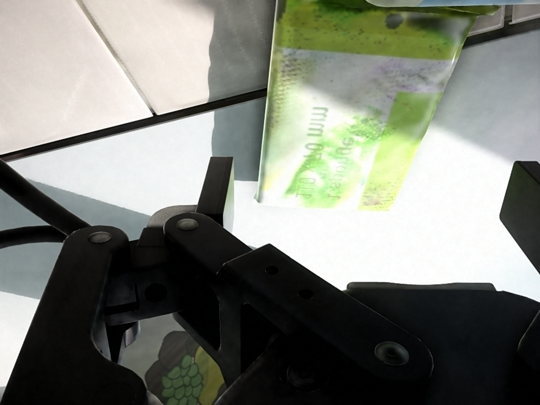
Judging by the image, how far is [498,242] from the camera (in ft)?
1.07

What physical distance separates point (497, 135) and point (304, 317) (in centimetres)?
20.2

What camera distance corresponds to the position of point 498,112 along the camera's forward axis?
23.6 cm

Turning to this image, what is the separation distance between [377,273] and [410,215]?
6.9cm

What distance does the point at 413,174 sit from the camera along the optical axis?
0.890 ft

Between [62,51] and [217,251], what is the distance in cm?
14.5

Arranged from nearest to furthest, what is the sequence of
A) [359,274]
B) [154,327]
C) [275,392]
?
[275,392], [154,327], [359,274]

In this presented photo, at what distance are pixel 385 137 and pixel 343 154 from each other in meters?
0.02

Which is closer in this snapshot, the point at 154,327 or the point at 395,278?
the point at 154,327

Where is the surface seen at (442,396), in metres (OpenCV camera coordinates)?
(0.027, 0.030, 0.079)

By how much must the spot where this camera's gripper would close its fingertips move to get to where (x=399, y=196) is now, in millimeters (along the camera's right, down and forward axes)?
(43, 7, 113)

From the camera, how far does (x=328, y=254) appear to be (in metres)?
0.34

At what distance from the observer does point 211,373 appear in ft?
0.97

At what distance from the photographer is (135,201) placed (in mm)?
286

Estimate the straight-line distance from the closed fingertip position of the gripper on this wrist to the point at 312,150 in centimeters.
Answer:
5.9

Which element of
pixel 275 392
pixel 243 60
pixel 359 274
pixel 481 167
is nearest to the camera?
pixel 275 392

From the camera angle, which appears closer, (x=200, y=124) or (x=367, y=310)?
(x=367, y=310)

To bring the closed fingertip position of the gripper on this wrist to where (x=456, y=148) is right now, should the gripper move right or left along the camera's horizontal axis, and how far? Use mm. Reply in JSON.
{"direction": "right", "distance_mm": 63}

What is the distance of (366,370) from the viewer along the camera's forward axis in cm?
7.4

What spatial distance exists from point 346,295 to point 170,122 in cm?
17.0

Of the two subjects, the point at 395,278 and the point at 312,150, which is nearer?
the point at 312,150

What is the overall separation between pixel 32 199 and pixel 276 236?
202 mm

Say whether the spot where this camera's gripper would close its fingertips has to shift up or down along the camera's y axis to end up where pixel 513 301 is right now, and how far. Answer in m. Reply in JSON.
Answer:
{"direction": "down", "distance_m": 0.030}

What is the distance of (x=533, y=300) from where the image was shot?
0.324 ft

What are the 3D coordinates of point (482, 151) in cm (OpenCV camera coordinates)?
(10.7, -2.6, 25.7)

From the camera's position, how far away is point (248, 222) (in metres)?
0.30

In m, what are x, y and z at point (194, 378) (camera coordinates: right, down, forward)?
(-0.044, 0.103, 0.298)
